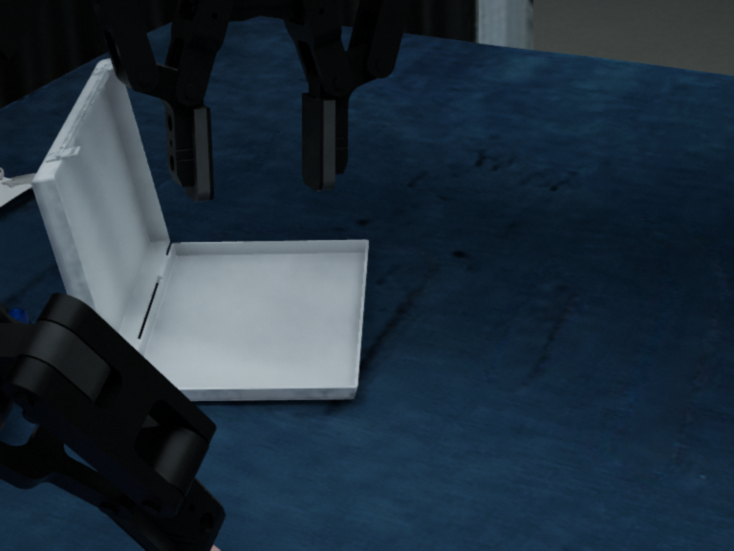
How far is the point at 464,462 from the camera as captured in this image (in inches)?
24.11

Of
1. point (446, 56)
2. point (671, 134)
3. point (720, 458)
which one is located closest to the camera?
point (720, 458)

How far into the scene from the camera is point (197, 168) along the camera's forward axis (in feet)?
2.06

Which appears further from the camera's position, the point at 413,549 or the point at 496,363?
the point at 496,363

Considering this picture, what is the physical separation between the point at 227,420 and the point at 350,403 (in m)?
0.05

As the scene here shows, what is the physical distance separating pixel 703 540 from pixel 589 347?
0.465ft

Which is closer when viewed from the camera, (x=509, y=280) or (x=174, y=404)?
(x=174, y=404)

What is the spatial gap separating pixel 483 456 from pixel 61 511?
0.524 feet

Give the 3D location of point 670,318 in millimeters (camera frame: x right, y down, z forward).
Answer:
(134, 19, 710)

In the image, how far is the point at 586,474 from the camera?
1.976 feet

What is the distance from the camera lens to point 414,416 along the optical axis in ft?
2.11

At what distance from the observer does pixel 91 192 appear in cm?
69.0

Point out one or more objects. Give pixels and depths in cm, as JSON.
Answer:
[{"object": "flat white case", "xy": [229, 339], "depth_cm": 70.2}]

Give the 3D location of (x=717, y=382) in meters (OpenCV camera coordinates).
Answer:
(0.144, 0.044, 0.660)

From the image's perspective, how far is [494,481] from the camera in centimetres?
60.0

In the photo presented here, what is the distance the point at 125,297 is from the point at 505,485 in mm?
209

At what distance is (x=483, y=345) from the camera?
2.274ft

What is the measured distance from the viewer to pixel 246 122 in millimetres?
941
